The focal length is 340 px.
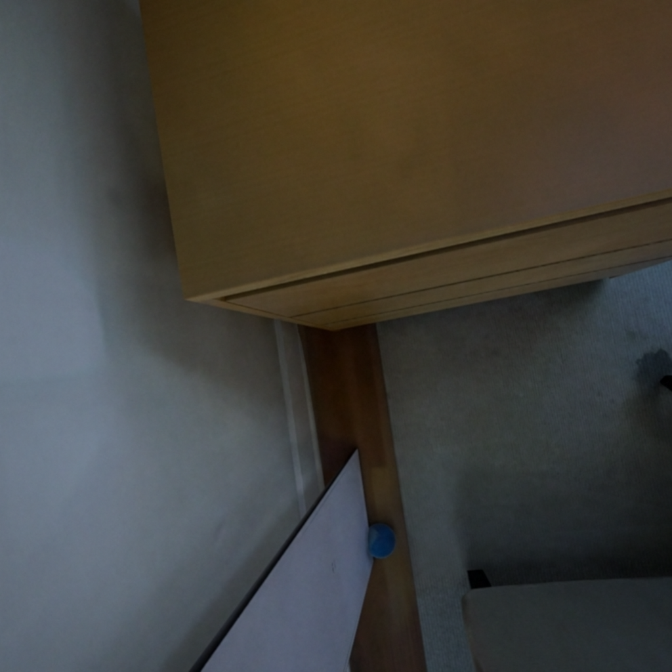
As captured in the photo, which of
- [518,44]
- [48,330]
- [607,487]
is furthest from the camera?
[607,487]

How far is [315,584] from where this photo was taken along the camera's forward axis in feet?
2.030

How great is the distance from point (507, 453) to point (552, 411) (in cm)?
17.6

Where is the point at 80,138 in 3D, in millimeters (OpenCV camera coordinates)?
(-286, -220, 384)

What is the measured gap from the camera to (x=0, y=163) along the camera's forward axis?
296 millimetres

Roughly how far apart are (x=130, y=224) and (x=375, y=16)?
358mm

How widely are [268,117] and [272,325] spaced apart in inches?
25.35

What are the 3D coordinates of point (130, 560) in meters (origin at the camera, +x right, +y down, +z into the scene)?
(-0.218, 0.238, 0.364)

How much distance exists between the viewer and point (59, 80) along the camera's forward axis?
0.368 m

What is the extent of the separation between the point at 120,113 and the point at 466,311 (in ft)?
3.030

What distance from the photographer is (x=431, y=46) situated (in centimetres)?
29.5

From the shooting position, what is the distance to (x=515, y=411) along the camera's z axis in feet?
3.303

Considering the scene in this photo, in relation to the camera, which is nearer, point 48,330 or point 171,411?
point 48,330

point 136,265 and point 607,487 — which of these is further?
point 607,487

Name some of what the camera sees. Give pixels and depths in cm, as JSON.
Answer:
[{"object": "blue ball", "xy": [378, 537], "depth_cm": 98.3}, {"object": "flat rectangular panel", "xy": [295, 615], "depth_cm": 52.6}]

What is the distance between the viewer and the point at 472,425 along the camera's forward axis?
3.364 ft

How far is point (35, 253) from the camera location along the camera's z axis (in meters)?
0.314

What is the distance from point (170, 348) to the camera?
0.484 meters
